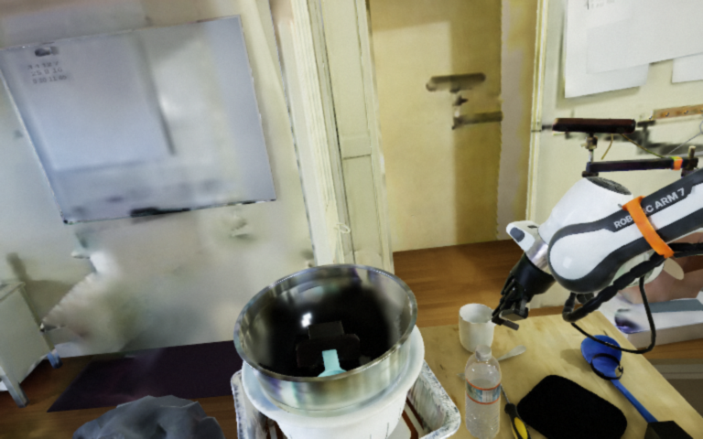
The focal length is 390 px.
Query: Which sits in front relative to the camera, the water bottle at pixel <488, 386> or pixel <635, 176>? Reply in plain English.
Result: Should be the water bottle at pixel <488, 386>.
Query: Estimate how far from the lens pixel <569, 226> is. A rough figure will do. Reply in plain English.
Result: That's 0.6 metres.
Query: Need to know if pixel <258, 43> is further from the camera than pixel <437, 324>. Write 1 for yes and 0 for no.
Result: 0
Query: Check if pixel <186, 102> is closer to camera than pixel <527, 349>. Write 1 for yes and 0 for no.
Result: 0
